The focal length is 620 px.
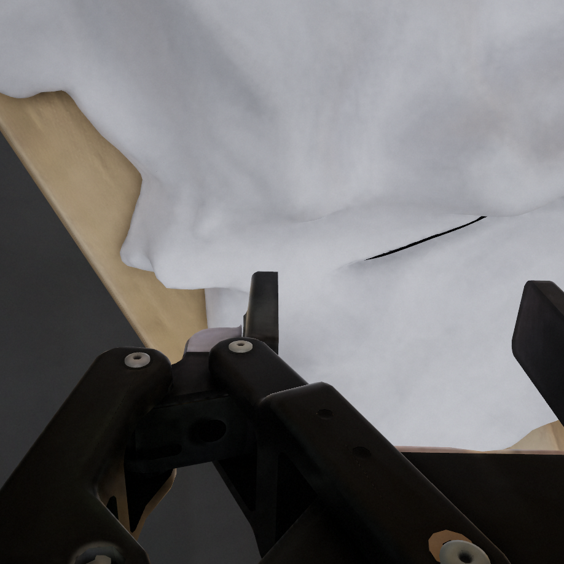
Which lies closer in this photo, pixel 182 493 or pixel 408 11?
pixel 408 11

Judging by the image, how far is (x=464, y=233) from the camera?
0.990 ft

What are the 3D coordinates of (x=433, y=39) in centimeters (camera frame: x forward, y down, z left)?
(22.6, -8.7, -5.5)

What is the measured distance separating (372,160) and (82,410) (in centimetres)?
17.5

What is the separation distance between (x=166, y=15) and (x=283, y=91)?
0.149 ft

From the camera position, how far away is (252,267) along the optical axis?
29.5 centimetres

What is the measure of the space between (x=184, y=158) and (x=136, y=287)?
114mm

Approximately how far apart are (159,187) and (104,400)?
0.21 meters

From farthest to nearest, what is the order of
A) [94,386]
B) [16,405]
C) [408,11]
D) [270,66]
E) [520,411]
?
1. [16,405]
2. [520,411]
3. [408,11]
4. [270,66]
5. [94,386]

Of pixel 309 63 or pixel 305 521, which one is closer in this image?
pixel 305 521

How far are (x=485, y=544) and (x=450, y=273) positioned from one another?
0.26 meters

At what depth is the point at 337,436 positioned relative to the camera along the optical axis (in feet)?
0.28

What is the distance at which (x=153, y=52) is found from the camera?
23.0 centimetres

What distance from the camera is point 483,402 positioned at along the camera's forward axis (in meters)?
0.35

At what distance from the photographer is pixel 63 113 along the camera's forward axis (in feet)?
1.01

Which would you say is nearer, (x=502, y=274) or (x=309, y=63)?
(x=309, y=63)

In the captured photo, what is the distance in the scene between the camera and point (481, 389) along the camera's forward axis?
1.123 ft

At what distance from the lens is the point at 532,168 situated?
0.23 metres

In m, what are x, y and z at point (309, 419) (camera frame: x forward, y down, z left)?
(0.089, 0.020, -0.004)

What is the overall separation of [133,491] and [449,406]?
261 mm

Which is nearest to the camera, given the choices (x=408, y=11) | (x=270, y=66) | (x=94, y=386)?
(x=94, y=386)

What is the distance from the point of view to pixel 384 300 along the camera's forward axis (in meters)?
0.30

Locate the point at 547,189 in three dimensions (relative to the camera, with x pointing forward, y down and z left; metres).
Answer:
(0.229, -0.034, -0.098)
